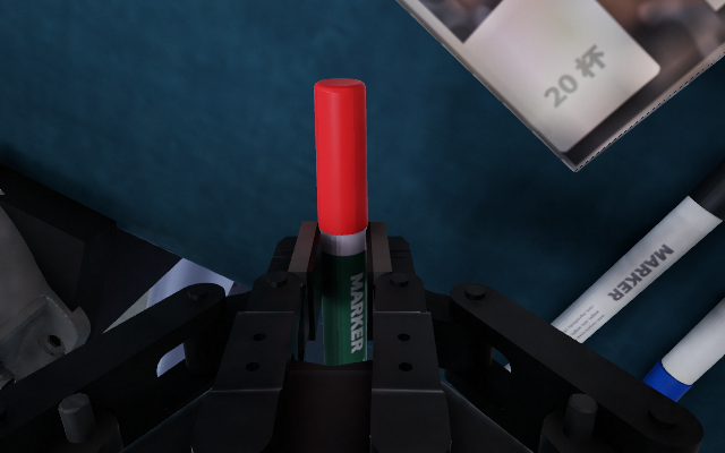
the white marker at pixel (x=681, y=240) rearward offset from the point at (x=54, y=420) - 104 mm.
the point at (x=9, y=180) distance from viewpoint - 266 mm.
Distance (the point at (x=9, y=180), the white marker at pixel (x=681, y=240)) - 305 mm.
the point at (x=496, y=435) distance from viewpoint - 89 mm.
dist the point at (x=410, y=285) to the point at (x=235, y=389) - 55 mm.
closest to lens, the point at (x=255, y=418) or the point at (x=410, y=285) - The point at (x=255, y=418).
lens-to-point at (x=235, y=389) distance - 91 mm.
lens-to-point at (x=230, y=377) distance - 94 mm.
